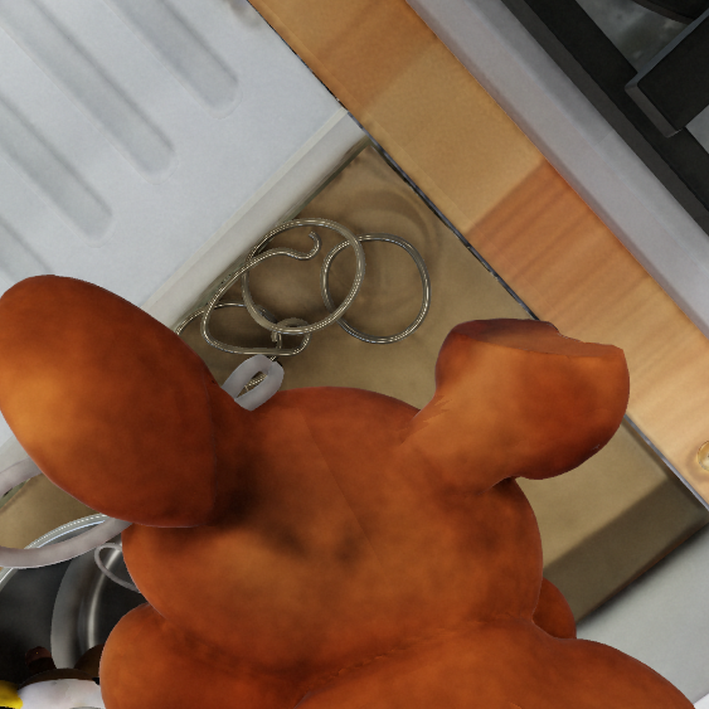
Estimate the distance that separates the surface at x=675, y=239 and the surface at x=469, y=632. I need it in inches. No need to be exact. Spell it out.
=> four inches
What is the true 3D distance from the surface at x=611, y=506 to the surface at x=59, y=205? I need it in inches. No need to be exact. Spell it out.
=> seven inches
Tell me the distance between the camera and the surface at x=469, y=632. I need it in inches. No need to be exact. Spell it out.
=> three inches
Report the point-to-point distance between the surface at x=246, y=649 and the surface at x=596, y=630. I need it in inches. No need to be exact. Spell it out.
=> eight inches
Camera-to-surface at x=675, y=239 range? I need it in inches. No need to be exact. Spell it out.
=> seven inches
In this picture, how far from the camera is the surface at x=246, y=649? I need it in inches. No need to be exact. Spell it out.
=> three inches
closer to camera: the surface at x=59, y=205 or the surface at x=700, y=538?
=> the surface at x=59, y=205
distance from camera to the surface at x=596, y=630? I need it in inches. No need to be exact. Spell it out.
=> eleven inches
